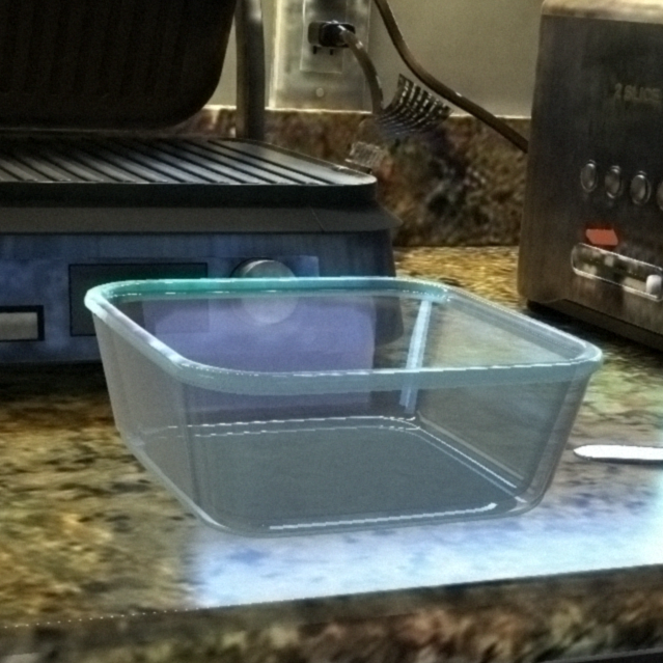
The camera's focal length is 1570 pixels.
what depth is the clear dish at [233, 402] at 0.503 metres
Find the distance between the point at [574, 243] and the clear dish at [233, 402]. 0.423 metres
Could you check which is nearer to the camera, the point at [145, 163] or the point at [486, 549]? the point at [486, 549]
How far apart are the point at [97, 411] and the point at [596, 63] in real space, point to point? 0.355 metres
